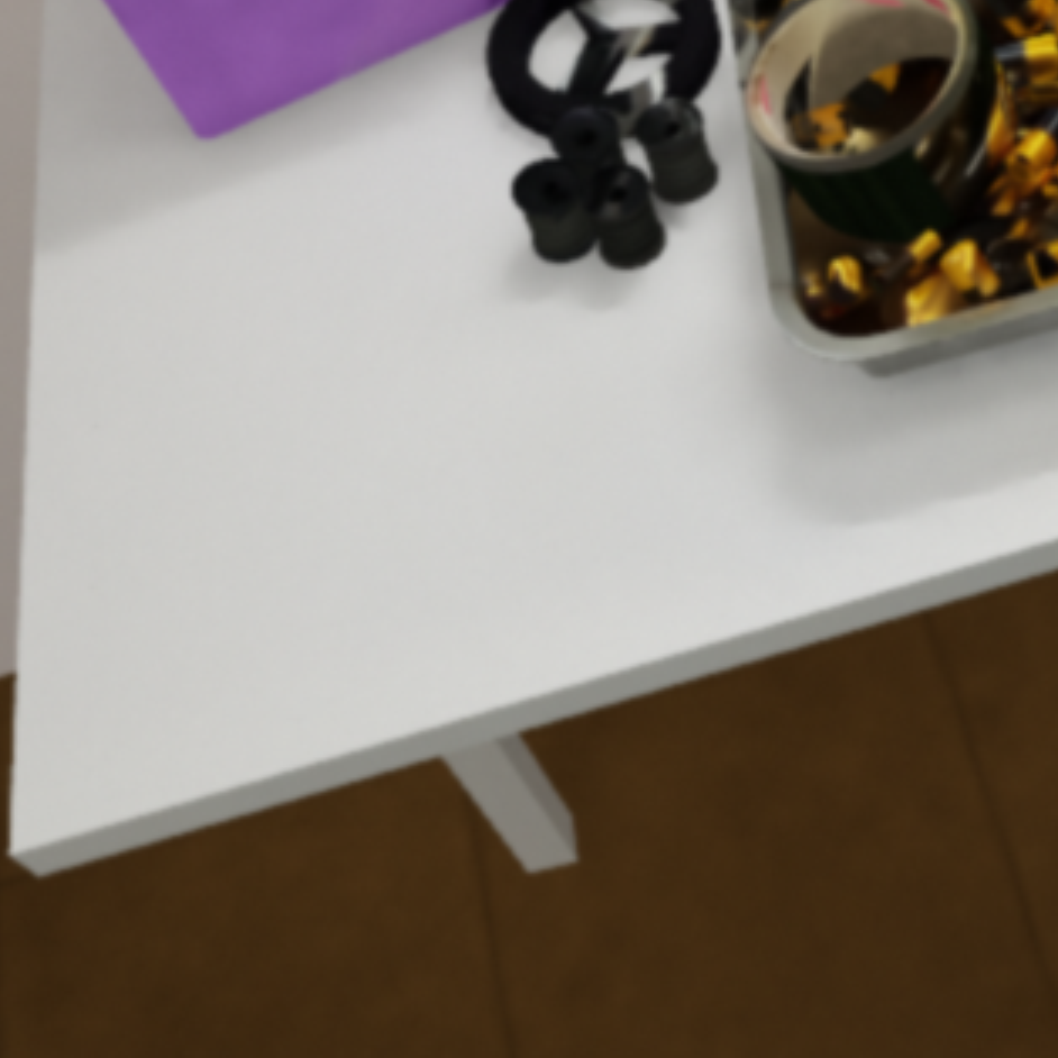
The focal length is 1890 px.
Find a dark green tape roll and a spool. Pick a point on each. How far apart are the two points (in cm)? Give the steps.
Dark green tape roll: pixel (884, 32), depth ~ 75.1 cm
Spool: pixel (554, 190), depth ~ 80.6 cm
Gap across the image ~ 14.8 cm
Depth gap = 80.6 - 75.1 = 5.5 cm
Distance = sqrt(gap across the image**2 + depth gap**2) = sqrt(14.8**2 + 5.5**2) = 15.8 cm
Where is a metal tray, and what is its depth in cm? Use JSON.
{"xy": [901, 358], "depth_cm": 74.0}
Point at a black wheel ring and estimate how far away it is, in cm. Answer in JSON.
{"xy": [685, 82], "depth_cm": 84.4}
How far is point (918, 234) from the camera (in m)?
0.731
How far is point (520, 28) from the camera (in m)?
0.875
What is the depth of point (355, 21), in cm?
87.0
